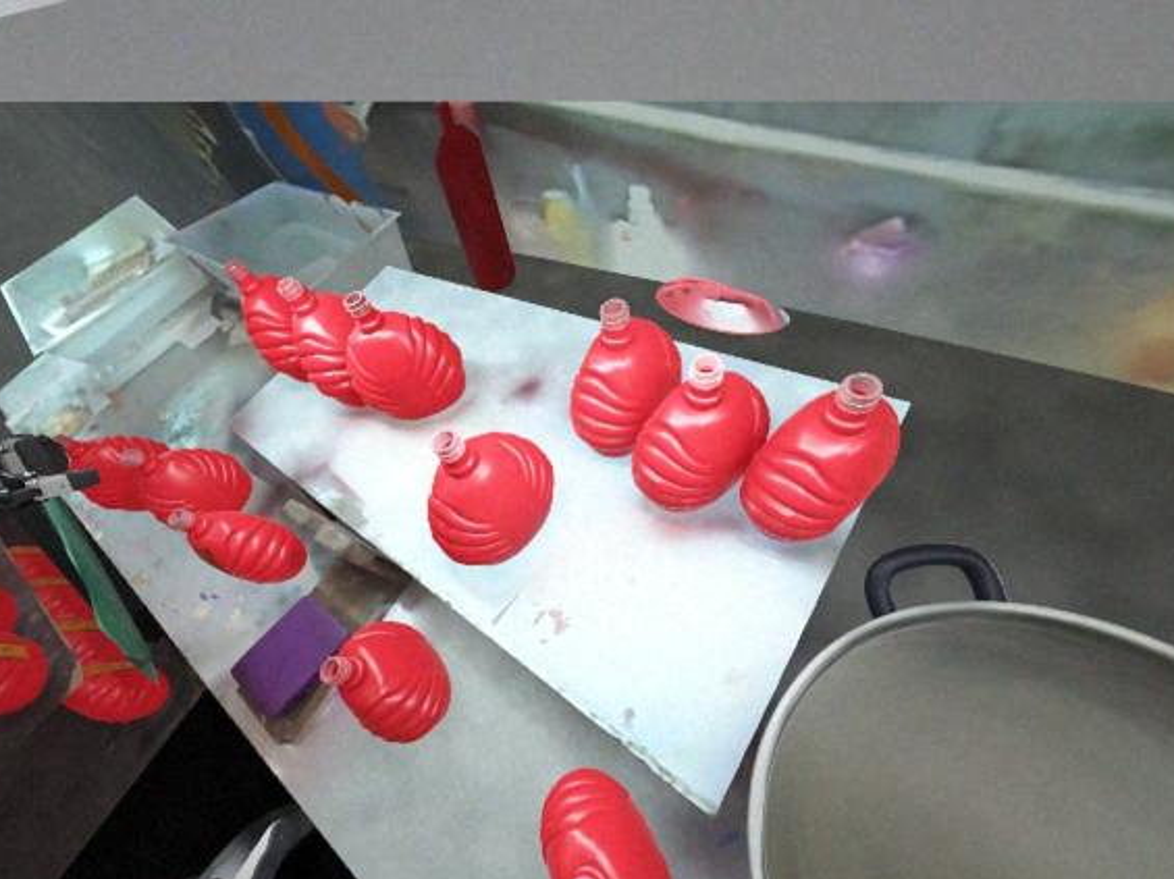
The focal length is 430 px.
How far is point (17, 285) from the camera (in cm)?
115.9
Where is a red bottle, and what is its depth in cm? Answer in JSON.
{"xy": [456, 179], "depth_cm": 68.6}
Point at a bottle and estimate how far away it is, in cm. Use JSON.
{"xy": [832, 462], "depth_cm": 29.6}
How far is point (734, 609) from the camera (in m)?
0.380
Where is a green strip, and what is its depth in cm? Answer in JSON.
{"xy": [119, 620], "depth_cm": 67.2}
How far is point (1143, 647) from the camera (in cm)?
25.1
